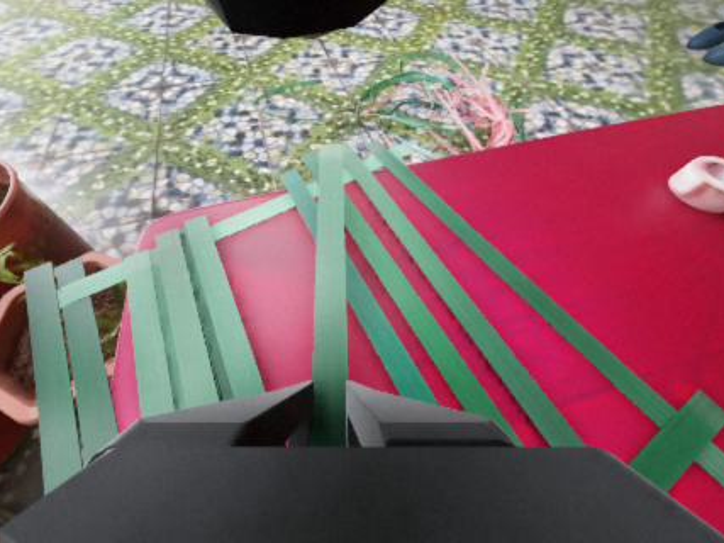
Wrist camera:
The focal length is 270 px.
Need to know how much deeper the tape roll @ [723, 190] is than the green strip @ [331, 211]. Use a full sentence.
The tape roll @ [723, 190] sits deeper in the scene than the green strip @ [331, 211], by 67mm.
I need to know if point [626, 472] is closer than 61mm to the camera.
Yes
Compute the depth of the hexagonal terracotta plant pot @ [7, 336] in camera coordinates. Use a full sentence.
The hexagonal terracotta plant pot @ [7, 336] lies at roughly 423mm from the camera.
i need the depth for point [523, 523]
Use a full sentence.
Measured from the camera, point [523, 523] is 28mm away.
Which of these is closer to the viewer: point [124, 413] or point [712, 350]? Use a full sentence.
In the comparison between point [124, 413] and point [712, 350], the closer to the camera is point [124, 413].
